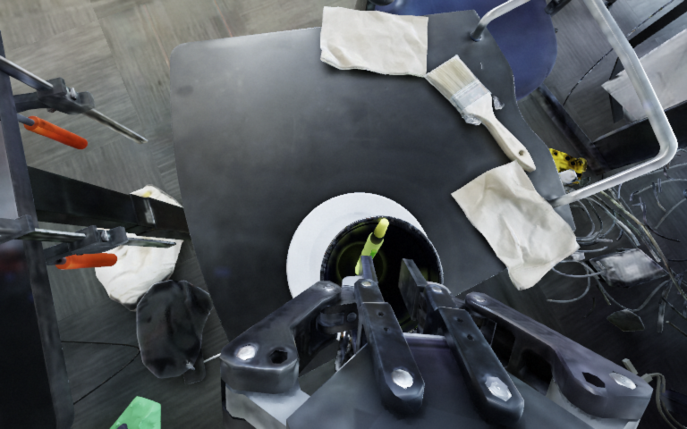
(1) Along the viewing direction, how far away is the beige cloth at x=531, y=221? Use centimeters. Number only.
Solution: 34.5
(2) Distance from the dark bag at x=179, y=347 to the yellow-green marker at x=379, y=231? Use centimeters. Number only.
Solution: 100.4
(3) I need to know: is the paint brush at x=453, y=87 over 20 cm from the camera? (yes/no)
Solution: yes
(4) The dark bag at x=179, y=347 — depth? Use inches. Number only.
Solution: 33.7
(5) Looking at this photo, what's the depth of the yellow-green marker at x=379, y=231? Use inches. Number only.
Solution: 7.2
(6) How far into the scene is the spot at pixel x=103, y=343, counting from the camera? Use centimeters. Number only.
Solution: 92.7
